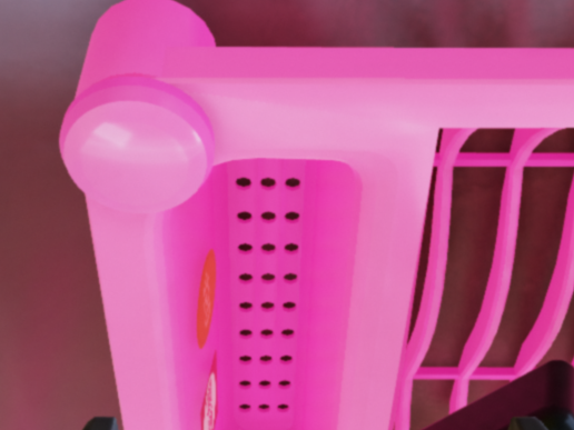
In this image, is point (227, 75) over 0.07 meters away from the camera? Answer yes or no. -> Yes.
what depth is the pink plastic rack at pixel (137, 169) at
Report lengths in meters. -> Close to 0.170 meters.
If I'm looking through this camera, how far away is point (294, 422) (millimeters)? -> Maybe 334 millimeters.
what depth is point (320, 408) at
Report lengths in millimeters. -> Around 271 millimeters.
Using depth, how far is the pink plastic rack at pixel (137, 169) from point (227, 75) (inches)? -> Roughly 1.0 inches in a straight line.
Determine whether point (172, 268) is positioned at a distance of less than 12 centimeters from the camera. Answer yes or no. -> No.
